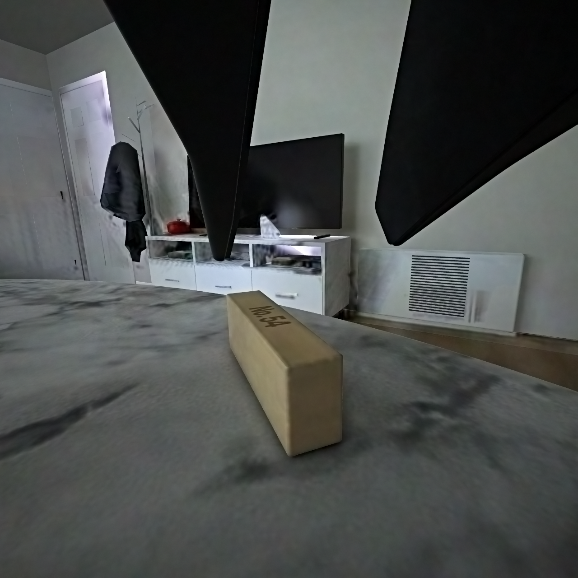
Query: What's the camera depth reading for the surface at (504, 440), in millimetres?
Result: 86 millimetres
Query: What depth does the camera see the surface at (49, 512) at, in millimetres?
Result: 69 millimetres
Query: What's the range from the camera to the surface at (217, 321), in millimetres?
Result: 184 millimetres
Query: Estimate how far from the lens the surface at (190, 295) is. Give it in millimetres.
Result: 241 millimetres
Query: Tell me the distance from the camera to the surface at (290, 545). Give it in millimetres.
Result: 61 millimetres
Query: Is it the case that the surface at (89, 324) lies farther from the camera than the surface at (390, 133)? (Y/N)
Result: Y
